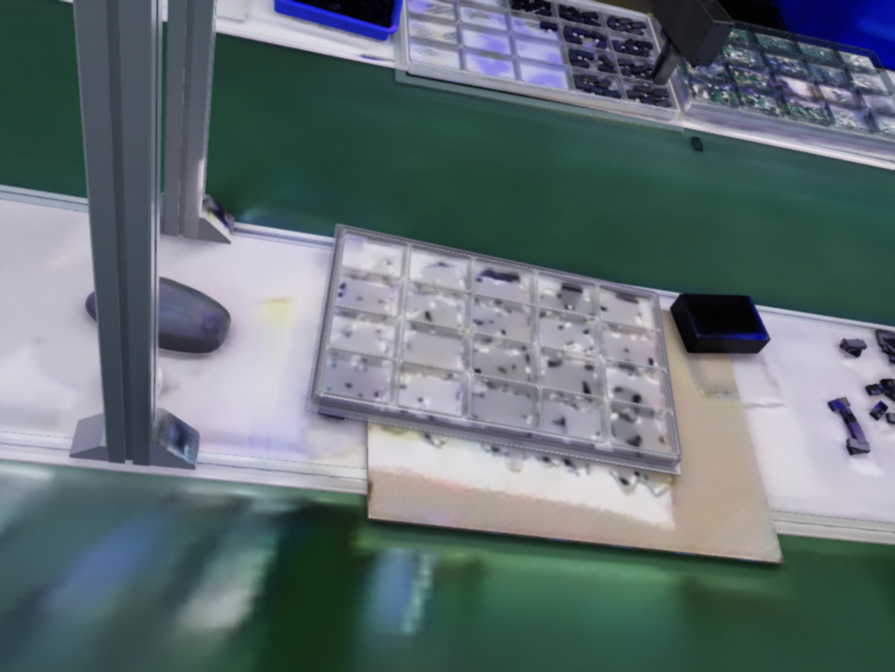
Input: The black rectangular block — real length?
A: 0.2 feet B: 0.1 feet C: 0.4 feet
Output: C
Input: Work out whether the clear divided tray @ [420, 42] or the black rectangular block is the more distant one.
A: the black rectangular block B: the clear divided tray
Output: B
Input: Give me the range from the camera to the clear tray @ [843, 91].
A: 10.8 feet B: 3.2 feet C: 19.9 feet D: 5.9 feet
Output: D
